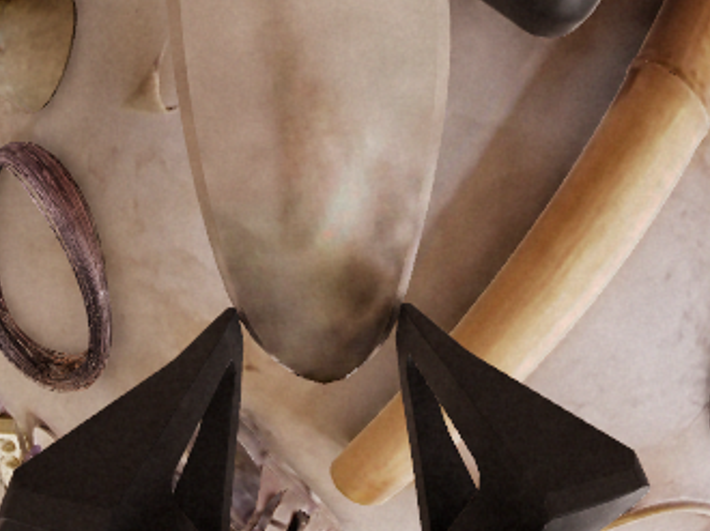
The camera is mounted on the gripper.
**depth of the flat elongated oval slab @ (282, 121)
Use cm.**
7.7 centimetres

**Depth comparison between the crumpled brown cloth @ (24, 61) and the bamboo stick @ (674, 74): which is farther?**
the crumpled brown cloth

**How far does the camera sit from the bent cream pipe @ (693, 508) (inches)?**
11.8 inches

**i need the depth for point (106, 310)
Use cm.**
34.5 centimetres

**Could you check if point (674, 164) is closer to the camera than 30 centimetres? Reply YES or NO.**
YES

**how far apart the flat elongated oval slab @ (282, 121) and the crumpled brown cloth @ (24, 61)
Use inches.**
16.3 inches

